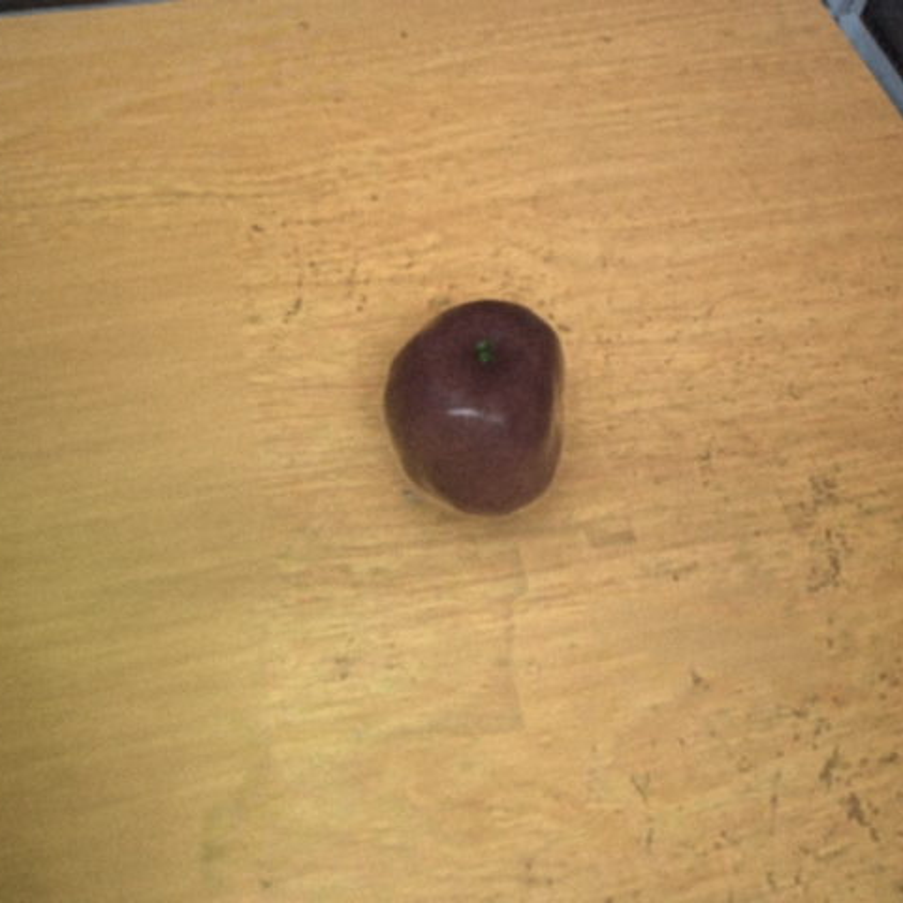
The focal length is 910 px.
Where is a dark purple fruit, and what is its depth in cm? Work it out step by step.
Pixel: (499, 360)
Edges: (474, 301), (474, 517)
Apparent span = 517 - 301 = 216 px
Physical span ≈ 6.5 cm
Distance = focal length · physical span / apparent span = 910 · 6.5 / 216 = 27.4 cm
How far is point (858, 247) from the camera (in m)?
0.366
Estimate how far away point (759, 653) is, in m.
0.278
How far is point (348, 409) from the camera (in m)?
0.317
